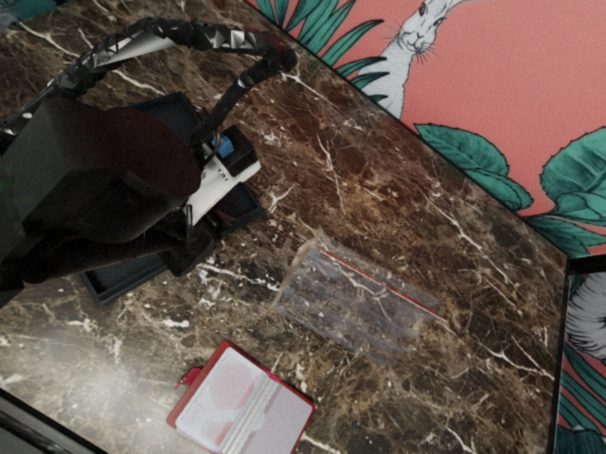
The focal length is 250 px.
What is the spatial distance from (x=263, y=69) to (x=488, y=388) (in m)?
0.581

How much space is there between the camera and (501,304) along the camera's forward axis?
0.499 meters

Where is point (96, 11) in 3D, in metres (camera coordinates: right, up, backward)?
(-0.352, 0.367, -0.428)

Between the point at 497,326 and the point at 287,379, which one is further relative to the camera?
the point at 497,326

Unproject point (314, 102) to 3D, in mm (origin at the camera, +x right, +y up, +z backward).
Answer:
(24, 253, -510)

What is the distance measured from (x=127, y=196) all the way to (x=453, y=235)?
1.820 ft

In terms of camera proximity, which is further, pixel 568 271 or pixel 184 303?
pixel 568 271

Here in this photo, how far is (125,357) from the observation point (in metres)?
0.303

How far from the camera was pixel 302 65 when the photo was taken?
53.0 cm

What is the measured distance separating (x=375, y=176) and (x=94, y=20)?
558mm

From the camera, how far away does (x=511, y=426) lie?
426 millimetres

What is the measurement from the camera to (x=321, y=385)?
35.8 centimetres

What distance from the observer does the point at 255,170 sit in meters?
0.256

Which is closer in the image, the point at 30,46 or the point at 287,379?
the point at 287,379

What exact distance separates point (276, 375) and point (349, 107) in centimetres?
51.5

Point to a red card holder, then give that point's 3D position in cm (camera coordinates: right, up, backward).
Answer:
[222, 388], at (-9.8, -19.8, -30.9)

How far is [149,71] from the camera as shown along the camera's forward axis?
0.423m

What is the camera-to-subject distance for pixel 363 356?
1.271 feet
